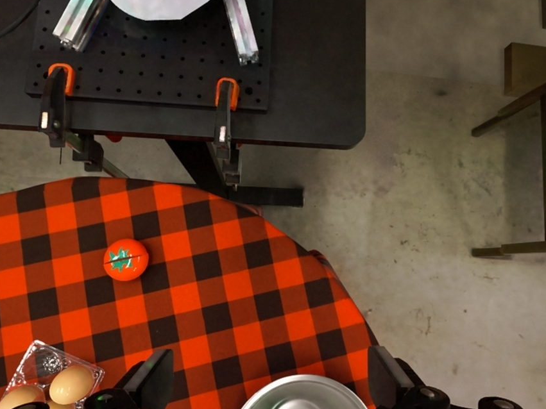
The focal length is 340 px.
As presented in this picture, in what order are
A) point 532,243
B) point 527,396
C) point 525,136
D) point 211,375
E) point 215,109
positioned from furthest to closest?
point 525,136
point 527,396
point 532,243
point 211,375
point 215,109

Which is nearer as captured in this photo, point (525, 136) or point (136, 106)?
point (136, 106)

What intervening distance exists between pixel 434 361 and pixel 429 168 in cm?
73.7

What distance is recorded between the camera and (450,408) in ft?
0.34

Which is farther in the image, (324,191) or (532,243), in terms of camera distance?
(324,191)

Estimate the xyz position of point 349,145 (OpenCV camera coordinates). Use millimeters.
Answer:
(103, -80, 465)

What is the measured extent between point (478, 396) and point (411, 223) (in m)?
0.67

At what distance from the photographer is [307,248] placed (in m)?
1.28

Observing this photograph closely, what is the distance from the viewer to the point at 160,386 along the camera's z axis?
0.427ft

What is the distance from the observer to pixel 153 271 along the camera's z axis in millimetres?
517

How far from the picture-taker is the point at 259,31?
0.47 m

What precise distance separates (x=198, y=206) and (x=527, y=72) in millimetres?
1570

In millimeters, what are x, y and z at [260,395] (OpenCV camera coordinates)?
(-16, 241, 423)

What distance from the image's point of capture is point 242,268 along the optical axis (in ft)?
1.72

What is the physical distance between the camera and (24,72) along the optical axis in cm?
45.9

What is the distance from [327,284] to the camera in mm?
527

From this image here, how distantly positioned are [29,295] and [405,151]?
4.250 feet

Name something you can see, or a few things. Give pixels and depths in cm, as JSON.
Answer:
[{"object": "red tomato", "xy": [120, 248], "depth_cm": 47.7}, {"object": "egg", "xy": [63, 390], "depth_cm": 42.0}]
